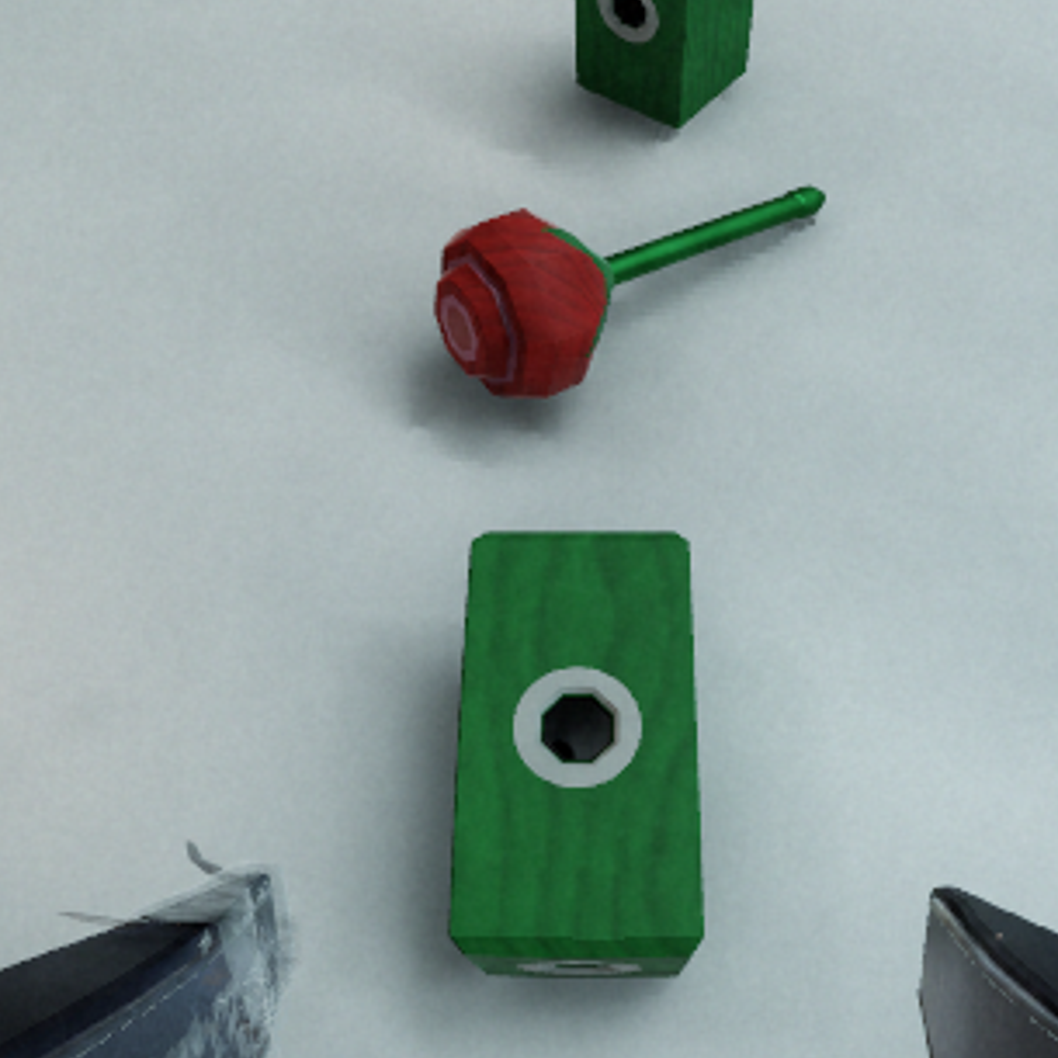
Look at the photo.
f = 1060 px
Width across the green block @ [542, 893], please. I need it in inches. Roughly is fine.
1

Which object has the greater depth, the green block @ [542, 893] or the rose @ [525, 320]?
rose

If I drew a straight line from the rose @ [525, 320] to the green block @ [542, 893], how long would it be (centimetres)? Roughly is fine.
8

